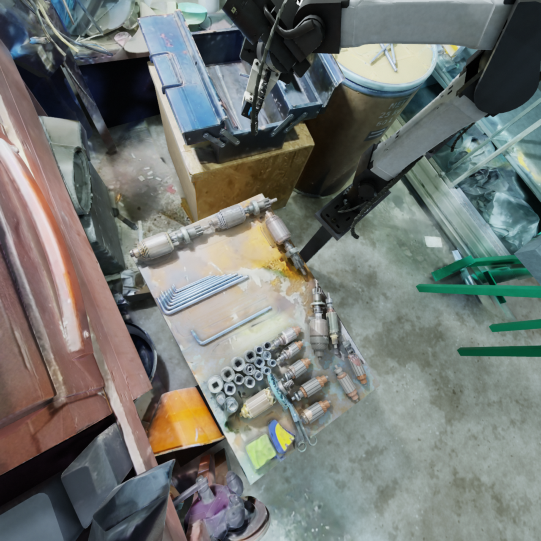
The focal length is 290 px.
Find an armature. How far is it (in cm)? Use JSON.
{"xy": [318, 328], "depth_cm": 71.8}
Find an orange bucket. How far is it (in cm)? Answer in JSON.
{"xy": [187, 426], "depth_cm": 83.3}
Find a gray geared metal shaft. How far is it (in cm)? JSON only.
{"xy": [149, 244], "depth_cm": 69.4}
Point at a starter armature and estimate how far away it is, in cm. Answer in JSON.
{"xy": [228, 216], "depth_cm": 75.3}
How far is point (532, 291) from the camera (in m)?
0.91
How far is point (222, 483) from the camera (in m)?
0.76
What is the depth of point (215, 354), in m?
0.70
